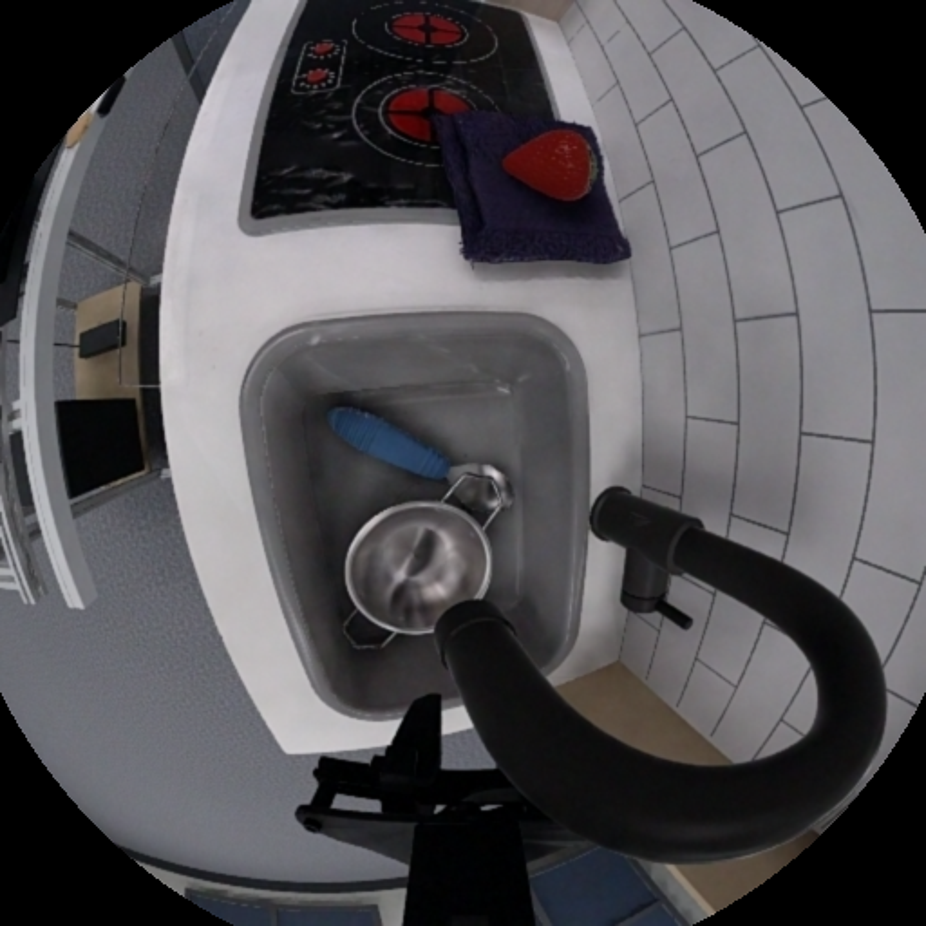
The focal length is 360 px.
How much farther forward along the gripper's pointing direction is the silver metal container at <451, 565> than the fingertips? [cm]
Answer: 13.1
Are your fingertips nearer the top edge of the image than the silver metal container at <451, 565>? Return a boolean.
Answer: false
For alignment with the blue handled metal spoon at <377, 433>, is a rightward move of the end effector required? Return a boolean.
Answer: false
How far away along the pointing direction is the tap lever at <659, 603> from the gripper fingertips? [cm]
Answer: 4.7
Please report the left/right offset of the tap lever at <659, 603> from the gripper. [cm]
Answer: right: 11.0
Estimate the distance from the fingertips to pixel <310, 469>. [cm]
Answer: 17.1
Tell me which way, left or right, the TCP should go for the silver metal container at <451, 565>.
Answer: left
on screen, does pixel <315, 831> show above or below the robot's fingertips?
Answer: below
